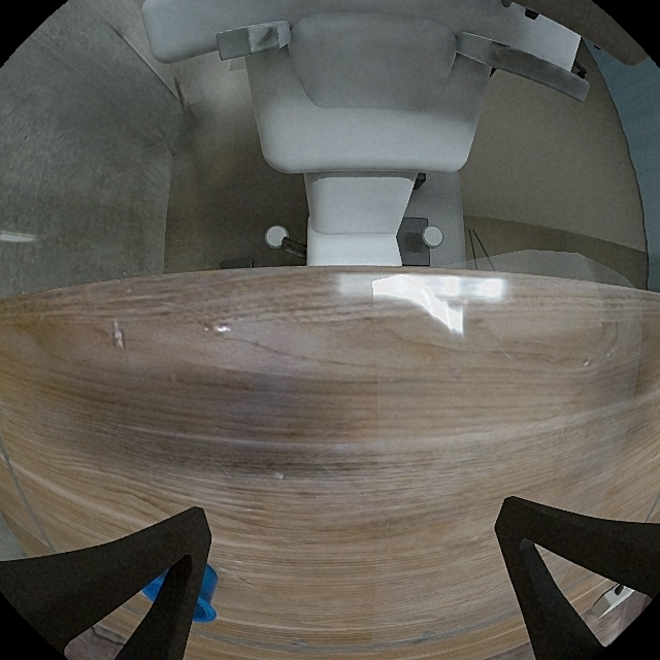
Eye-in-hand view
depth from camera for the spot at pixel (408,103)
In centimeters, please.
27
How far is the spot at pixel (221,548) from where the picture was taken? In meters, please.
0.19
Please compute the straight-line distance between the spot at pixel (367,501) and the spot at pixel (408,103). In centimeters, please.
42
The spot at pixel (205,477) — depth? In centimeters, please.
18
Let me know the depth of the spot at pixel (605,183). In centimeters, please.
93
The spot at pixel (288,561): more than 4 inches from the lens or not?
yes
